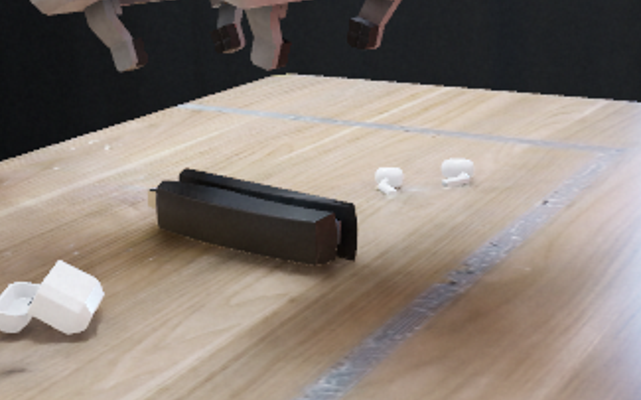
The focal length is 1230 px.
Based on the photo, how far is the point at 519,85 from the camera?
2540mm

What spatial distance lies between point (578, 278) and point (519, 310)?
69 millimetres

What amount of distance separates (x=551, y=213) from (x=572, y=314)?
0.200 meters

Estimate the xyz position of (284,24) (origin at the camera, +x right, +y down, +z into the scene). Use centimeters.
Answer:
(-8.0, -39.7, 276.1)

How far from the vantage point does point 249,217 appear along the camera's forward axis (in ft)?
2.576

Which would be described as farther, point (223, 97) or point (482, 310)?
point (223, 97)

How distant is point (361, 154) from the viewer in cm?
106.9

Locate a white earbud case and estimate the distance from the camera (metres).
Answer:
(75, 306), 0.664 metres

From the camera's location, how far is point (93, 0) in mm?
778

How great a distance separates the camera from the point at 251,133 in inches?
45.52

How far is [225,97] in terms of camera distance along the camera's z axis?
1327 mm

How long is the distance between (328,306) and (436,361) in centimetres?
9.6

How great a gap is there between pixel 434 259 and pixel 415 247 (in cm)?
2.7

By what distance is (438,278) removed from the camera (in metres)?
0.759

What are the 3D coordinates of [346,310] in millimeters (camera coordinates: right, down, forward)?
(14, 63, 707)

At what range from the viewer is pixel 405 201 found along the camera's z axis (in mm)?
924
